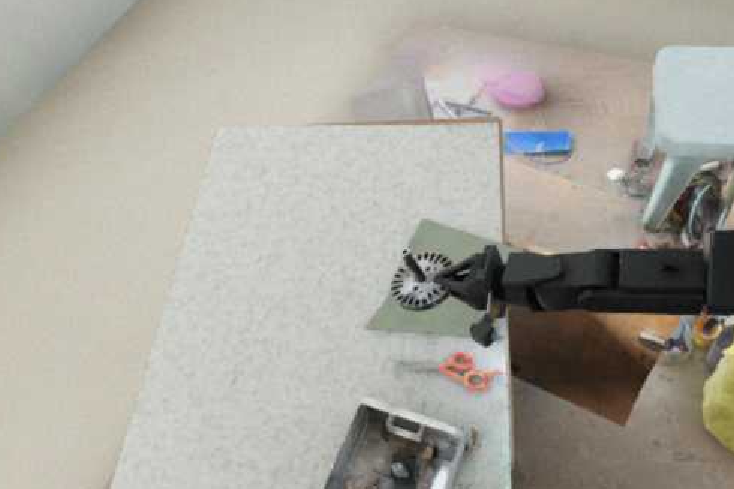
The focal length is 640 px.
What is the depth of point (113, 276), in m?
2.237
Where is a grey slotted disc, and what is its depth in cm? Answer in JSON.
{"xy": [412, 281], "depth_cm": 99.7}
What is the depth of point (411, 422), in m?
0.977
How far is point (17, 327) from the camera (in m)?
2.162
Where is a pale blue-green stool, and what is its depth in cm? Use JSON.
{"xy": [695, 87], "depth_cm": 184.6}
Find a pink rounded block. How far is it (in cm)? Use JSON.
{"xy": [511, 87], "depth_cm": 245.2}
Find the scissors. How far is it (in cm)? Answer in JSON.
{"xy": [424, 366], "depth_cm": 105.7}
